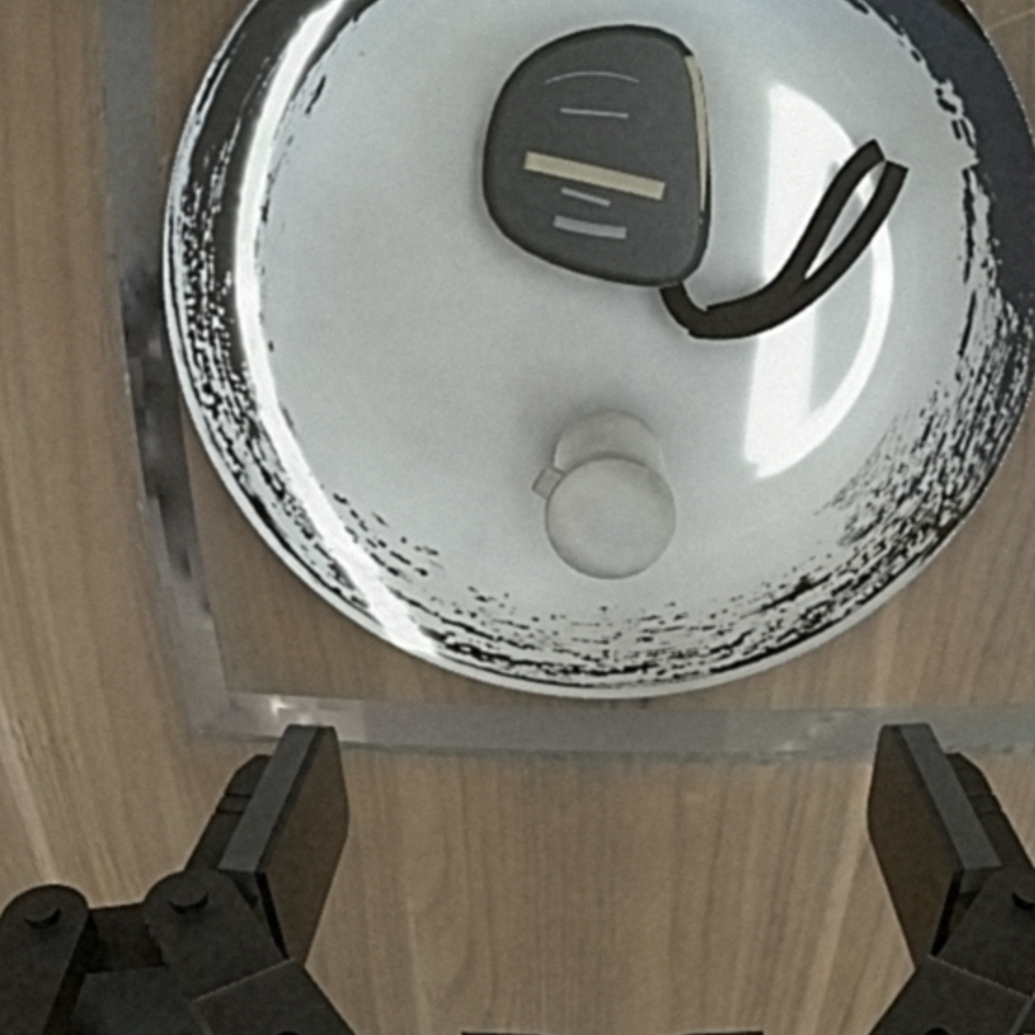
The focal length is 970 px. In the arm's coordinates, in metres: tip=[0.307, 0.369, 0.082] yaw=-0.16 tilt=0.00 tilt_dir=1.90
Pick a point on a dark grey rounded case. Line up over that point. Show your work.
Dark grey rounded case: at (568, 187)
Spot straight below the gripper: (606, 529)
Gap right in the image ≈ -0.010 m
Gap up in the image ≈ 0.085 m
Image right, in the arm's axes = (cos(yaw), sin(yaw)) = (cos(-0.16), sin(-0.16)) = (0.987, -0.159)
Image up, in the arm's axes = (-sin(yaw), cos(yaw)) = (0.159, 0.987)
Move = gap right × image right + gap up × image up = -0.010 × (0.987, -0.159) + 0.085 × (0.159, 0.987) = (0.004, 0.085) m
Target = tip + move = (0.307, 0.369) + (0.004, 0.085) = (0.311, 0.454) m
Distance to move = √(0.004² + 0.085²) = 0.085 m
Lined up before the move (within 0.02 m)? 0.085 ≥ 0.02, so no
